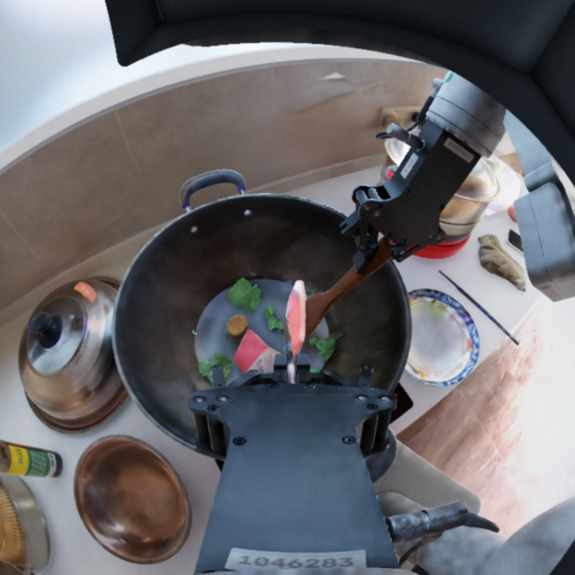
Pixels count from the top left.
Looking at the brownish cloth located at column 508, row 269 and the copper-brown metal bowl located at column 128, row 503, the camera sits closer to the copper-brown metal bowl.
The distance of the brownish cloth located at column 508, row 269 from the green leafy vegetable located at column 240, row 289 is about 61.1 cm.
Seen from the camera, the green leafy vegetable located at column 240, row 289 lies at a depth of 44.8 cm.
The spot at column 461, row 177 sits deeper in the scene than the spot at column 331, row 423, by 7.9 cm.
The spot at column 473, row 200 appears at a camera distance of 39.9 cm.
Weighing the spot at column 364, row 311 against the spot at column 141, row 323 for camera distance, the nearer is the spot at column 141, row 323.
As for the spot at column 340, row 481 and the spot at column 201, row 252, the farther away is the spot at column 201, row 252.
